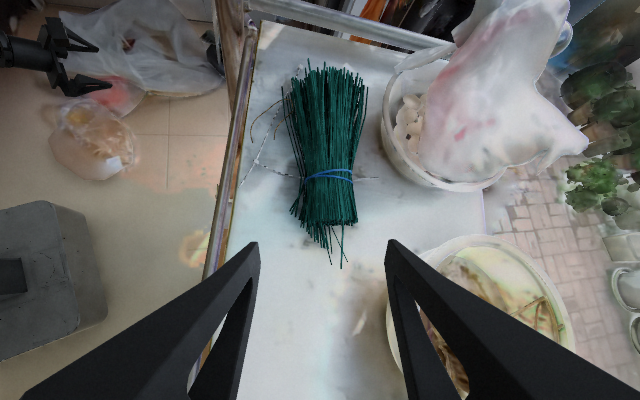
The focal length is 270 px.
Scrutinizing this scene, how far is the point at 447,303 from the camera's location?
6.4 cm

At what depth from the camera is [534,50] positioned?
0.16 meters

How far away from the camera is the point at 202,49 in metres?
1.49

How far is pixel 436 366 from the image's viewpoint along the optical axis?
87 millimetres

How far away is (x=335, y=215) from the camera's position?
0.19 m

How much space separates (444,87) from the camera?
0.19 m

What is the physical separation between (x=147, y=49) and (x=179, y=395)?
69.44 inches

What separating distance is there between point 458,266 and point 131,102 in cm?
158.4

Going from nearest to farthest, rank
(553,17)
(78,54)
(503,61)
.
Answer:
1. (553,17)
2. (503,61)
3. (78,54)

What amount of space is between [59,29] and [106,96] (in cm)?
91.4

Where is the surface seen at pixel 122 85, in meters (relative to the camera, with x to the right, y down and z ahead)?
(-0.930, -0.539, 1.249)

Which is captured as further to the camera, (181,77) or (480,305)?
(181,77)

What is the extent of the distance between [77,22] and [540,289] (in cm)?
186.5

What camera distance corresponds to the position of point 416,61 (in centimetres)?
23.7

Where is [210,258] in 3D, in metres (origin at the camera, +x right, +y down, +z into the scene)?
(-0.087, 0.047, 0.211)

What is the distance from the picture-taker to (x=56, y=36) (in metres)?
0.49

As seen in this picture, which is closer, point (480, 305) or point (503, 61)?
point (480, 305)
